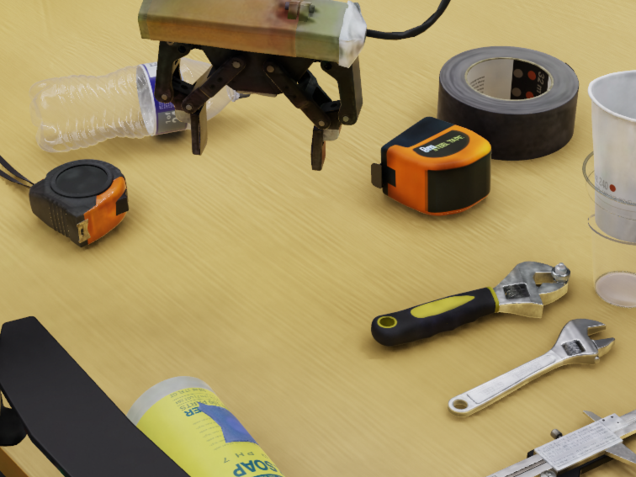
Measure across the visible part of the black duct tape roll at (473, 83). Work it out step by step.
Real size: about 12.4 cm
Edges: (438, 99), (576, 107)
Size in the image = sqrt((576 - 438)^2 + (107 - 99)^2) = 138 px
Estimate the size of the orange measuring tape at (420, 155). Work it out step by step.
Real size: about 9.9 cm
Edges: (385, 144), (490, 190)
Size in the image = sqrt((490 - 385)^2 + (190 - 144)^2) = 115 px
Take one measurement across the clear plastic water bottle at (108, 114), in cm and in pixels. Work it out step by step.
Real size: about 5.6 cm
Edges: (102, 75), (113, 137)
Size in the image = sqrt((113 - 102)^2 + (137 - 75)^2) = 63 px
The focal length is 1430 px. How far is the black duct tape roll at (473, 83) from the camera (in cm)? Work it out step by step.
Depth = focal length * real size / size in the image = 1430 * 12.4 / 138 = 128.5 cm
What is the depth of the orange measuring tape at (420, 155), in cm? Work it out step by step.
Depth = focal length * real size / size in the image = 1430 * 9.9 / 115 = 123.1 cm
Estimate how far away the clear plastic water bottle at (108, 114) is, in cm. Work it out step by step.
Depth = focal length * real size / size in the image = 1430 * 5.6 / 63 = 127.1 cm
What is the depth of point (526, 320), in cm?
109.5
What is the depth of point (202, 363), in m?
1.048
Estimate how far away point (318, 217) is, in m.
1.205
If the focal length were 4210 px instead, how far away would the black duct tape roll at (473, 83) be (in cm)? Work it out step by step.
Depth = focal length * real size / size in the image = 4210 * 12.4 / 138 = 378.3 cm
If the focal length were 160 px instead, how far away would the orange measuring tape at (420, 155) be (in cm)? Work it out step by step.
Depth = focal length * real size / size in the image = 160 * 9.9 / 115 = 13.8 cm
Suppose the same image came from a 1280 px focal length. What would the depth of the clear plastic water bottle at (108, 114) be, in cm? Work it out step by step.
Depth = focal length * real size / size in the image = 1280 * 5.6 / 63 = 113.8 cm
